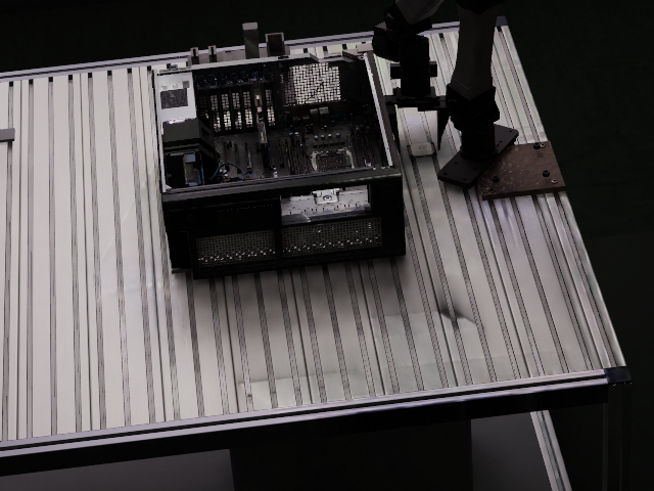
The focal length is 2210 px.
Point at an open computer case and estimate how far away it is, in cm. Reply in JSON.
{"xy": [313, 161], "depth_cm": 412.6}
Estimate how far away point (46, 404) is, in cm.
363.7
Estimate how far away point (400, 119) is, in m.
4.270
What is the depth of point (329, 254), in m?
3.882
